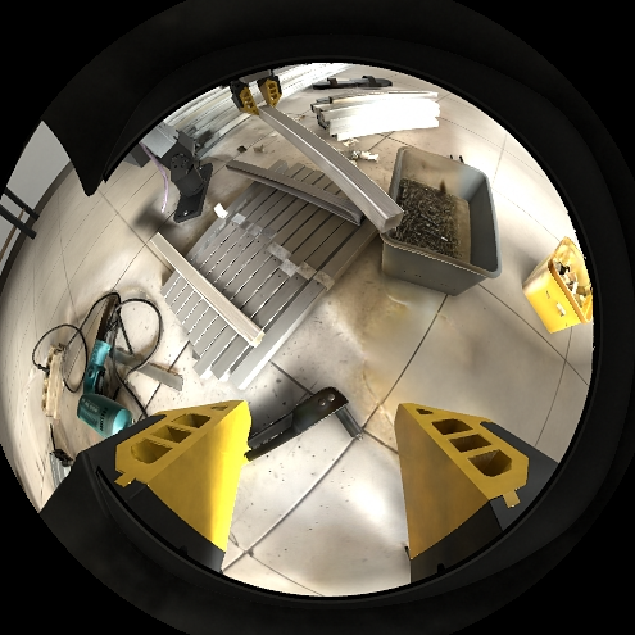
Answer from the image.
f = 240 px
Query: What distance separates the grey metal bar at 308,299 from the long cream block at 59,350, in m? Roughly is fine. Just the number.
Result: 0.69
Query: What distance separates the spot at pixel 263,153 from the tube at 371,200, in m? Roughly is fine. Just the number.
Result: 0.47
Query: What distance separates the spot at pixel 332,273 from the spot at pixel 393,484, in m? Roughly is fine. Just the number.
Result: 0.32
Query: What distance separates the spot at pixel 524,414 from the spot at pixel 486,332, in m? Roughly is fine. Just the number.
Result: 0.16
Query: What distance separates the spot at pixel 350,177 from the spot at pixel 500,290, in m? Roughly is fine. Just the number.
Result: 0.33
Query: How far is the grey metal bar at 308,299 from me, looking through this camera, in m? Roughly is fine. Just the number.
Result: 0.34
